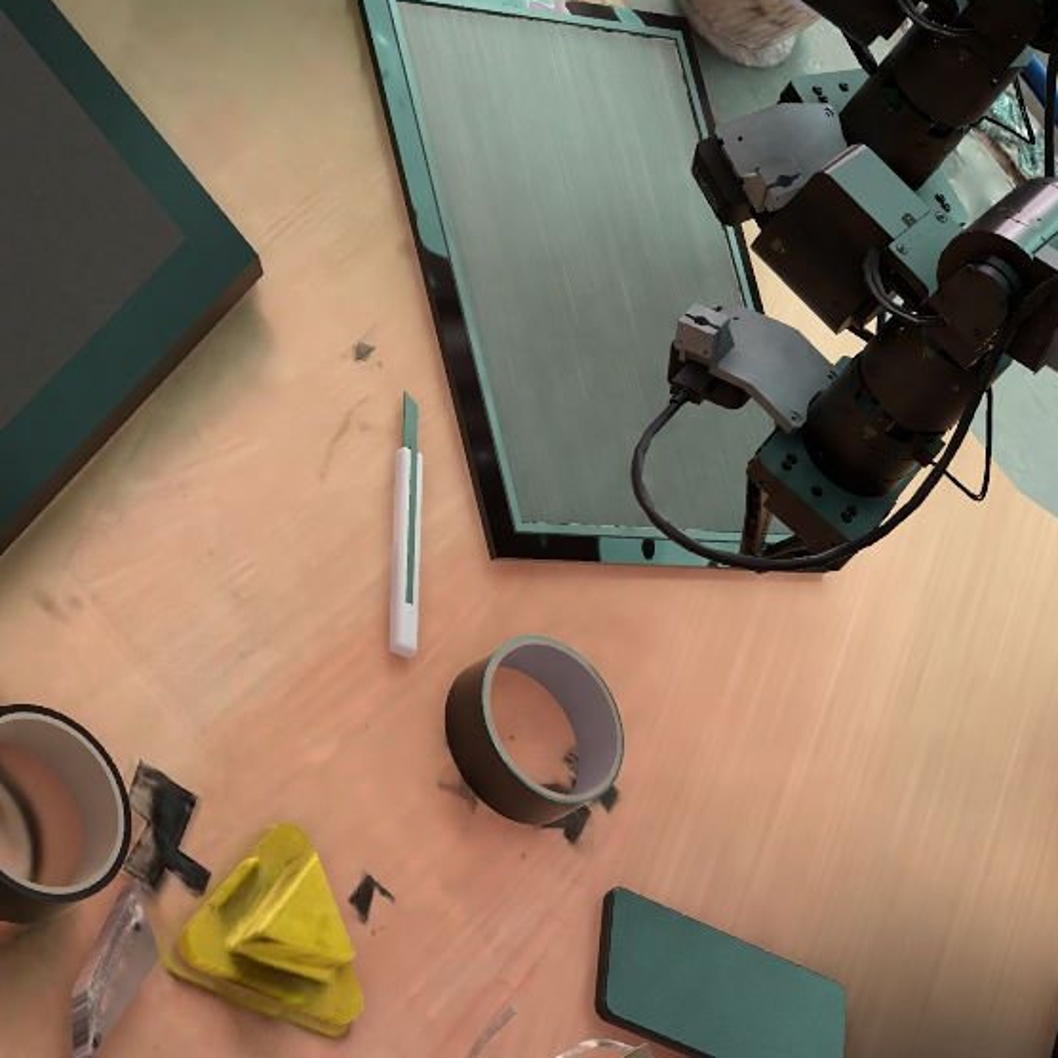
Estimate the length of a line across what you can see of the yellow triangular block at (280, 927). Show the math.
True size: about 8.4 cm
Edges: (226, 879), (363, 1002)
Size in the image = sqrt((363 - 226)^2 + (1002 - 879)^2) = 184 px
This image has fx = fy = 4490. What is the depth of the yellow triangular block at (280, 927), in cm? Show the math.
Distance from the camera = focal length * true size / size in the image = 4490 * 8.4 / 184 = 205.0 cm
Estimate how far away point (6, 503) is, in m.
1.974
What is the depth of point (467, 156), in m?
2.270
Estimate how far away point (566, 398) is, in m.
2.248
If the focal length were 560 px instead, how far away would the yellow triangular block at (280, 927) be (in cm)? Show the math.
Distance from the camera = focal length * true size / size in the image = 560 * 8.4 / 184 = 25.6 cm
